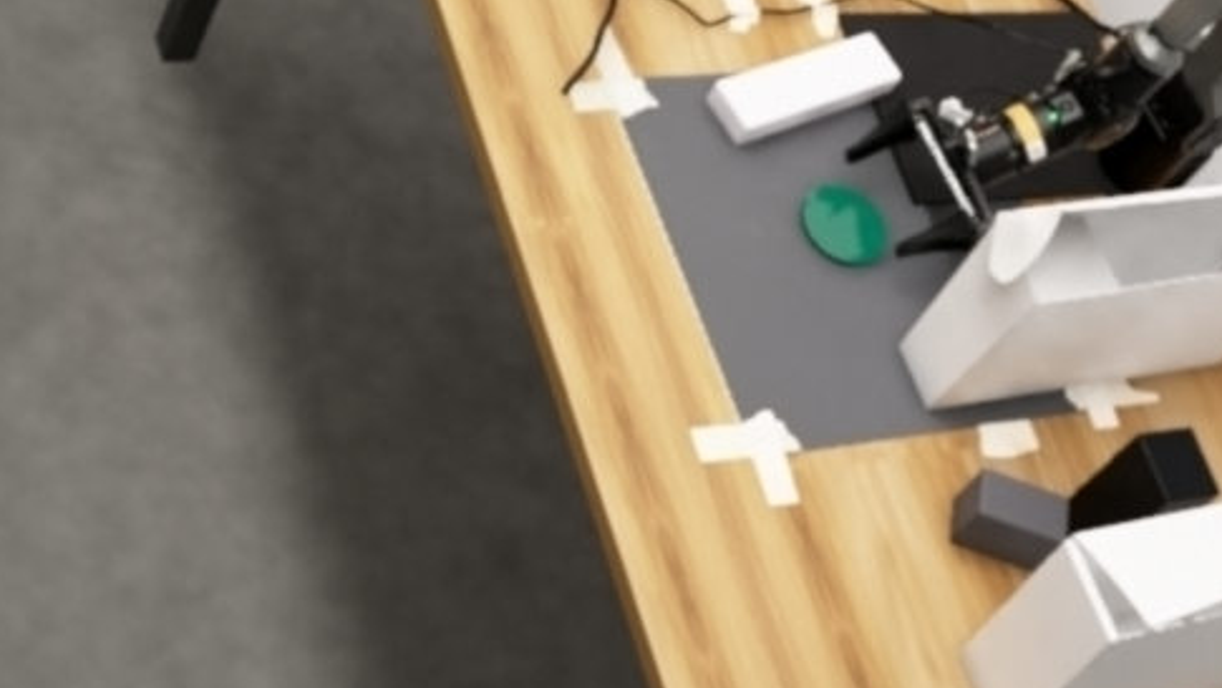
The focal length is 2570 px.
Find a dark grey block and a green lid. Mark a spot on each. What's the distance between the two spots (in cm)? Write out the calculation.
Dark grey block: at (1001, 527), depth ≈ 220.5 cm
Green lid: at (842, 220), depth ≈ 236.3 cm
Gap in the image plane ≈ 30.6 cm
Depth gap = 236.3 - 220.5 = 15.8 cm
Total distance = √(gap in the image plane² + depth gap²) = √(30.6² + 15.8²) = 34.4 cm
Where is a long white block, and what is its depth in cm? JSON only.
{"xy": [835, 66], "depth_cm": 242.9}
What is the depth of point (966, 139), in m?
2.308
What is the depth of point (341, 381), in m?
2.923
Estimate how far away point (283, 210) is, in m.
3.008
